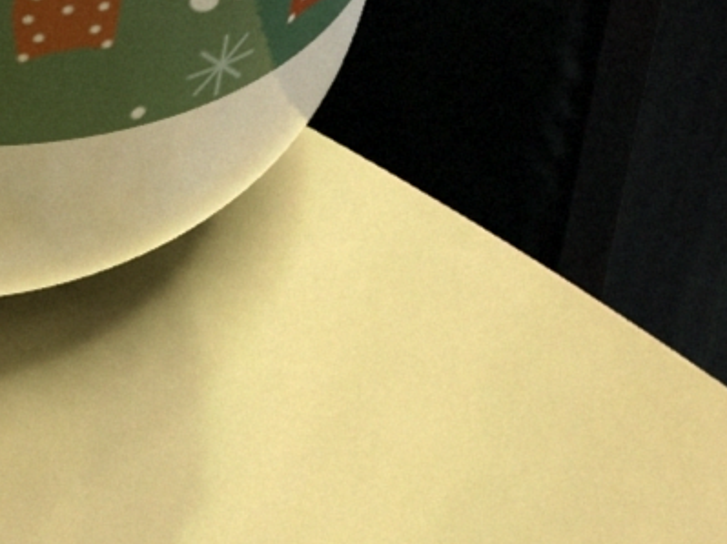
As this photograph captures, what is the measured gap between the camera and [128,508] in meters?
0.534

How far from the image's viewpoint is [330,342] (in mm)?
562

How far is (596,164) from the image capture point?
1.114 metres

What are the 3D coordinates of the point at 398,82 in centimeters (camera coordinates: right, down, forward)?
(0.9, -4.8, 110.9)

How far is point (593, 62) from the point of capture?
1.074 meters

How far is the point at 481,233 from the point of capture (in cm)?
58.2

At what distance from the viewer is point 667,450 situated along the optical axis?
0.555 m

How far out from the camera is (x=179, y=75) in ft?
1.693

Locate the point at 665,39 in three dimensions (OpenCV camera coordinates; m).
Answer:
(0.126, -0.097, 1.810)

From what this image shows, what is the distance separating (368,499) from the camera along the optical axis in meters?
0.541

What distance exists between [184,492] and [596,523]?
5.2cm

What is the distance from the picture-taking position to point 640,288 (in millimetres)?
1689

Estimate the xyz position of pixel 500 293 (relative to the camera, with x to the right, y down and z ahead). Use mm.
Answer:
(18, 3, 573)
